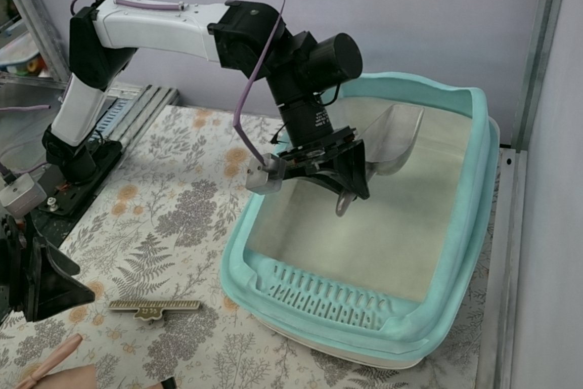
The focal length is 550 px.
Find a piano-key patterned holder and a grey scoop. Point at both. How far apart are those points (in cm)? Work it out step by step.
Piano-key patterned holder: at (154, 310), depth ~ 84.5 cm
Grey scoop: at (403, 125), depth ~ 84.5 cm
Offset in the image plane ~ 47.3 cm
Depth offset = 84.5 - 84.5 = 0.0 cm
Total distance = sqrt(offset in the image plane**2 + depth offset**2) = sqrt(47.3**2 + 0.0**2) = 47.3 cm
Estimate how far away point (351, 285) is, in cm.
73.0
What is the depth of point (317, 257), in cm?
88.0
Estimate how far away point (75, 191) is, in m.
1.055
